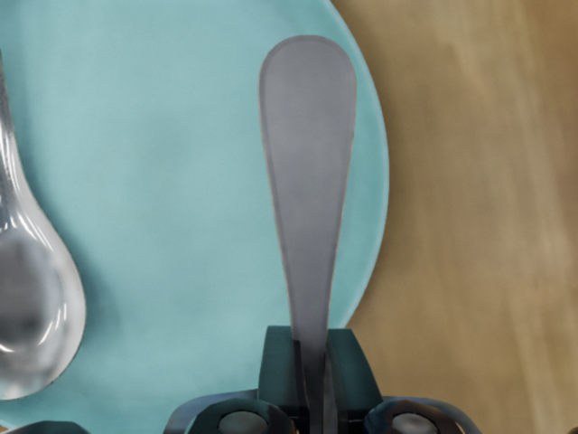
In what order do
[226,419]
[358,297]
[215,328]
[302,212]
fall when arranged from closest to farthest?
1. [226,419]
2. [302,212]
3. [358,297]
4. [215,328]

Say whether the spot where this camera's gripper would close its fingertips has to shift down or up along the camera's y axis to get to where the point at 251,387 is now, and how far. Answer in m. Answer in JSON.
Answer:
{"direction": "down", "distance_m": 0.029}

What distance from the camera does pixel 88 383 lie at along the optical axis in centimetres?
15.4

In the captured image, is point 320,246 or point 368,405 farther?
point 320,246

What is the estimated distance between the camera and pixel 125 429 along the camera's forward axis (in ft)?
0.466

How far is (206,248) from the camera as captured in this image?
0.151m

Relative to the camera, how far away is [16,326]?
0.140 meters

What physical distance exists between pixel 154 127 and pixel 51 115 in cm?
3.8

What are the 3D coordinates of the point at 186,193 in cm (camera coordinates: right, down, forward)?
(-3.9, -0.9, 14.9)

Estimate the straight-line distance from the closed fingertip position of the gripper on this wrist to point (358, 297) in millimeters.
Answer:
51

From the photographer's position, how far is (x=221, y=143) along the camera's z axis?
14.8 centimetres

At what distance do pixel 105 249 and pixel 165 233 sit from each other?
2.4 cm

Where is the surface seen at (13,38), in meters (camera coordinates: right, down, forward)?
(-0.102, -0.066, 0.145)

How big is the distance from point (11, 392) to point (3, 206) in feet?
0.213

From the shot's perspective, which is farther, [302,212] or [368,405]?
[302,212]

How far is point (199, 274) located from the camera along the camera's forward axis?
15.1 cm

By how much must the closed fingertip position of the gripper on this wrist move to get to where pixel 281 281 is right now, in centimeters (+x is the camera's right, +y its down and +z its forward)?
(-0.7, -0.9, 6.6)

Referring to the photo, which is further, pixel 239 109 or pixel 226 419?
pixel 239 109

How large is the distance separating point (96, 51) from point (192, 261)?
0.280 feet

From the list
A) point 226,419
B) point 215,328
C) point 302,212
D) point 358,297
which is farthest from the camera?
point 215,328

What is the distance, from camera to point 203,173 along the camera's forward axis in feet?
0.487

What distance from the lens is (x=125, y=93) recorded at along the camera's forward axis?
5.76 inches

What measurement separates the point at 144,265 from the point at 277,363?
0.334ft

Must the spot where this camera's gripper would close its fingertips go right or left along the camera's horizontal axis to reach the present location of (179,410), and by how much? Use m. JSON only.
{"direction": "left", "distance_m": 0.019}

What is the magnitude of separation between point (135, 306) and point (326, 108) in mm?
119

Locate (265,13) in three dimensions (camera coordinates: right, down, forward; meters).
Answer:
(-0.009, -0.075, 0.145)

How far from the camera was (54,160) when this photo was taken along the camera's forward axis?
14.8 centimetres
